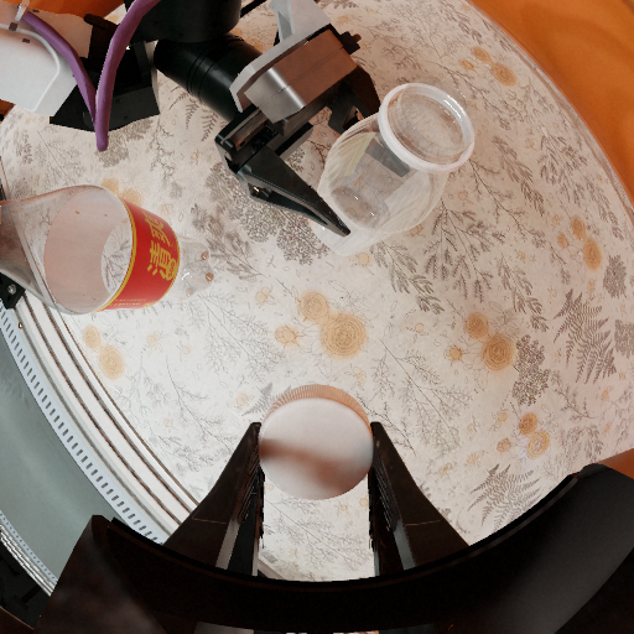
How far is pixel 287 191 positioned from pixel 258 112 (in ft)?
0.17

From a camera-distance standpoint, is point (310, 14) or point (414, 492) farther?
point (310, 14)

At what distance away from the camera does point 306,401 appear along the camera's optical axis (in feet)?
0.32

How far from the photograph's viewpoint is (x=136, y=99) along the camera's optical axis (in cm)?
16.5

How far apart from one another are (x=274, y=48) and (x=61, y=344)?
39.6 cm

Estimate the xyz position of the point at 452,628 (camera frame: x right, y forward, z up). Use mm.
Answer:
(9, 14, -22)

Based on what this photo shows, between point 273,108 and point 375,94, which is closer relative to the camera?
point 273,108

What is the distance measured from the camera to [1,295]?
11.95 inches

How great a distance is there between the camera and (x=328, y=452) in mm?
98

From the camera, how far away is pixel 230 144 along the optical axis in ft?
0.54

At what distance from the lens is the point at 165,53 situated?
162 millimetres

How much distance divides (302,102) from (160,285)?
0.14 metres

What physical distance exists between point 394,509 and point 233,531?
40 mm

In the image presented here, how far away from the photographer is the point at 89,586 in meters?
0.01

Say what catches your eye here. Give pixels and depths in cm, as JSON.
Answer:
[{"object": "clear bottle", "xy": [100, 273], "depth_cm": 13.0}, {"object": "larger plain white bottle cap", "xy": [299, 432], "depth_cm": 9.7}]

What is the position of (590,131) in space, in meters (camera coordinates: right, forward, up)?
(0.403, 0.307, 0.273)

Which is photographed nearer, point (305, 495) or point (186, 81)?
point (305, 495)

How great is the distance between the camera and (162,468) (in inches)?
12.82
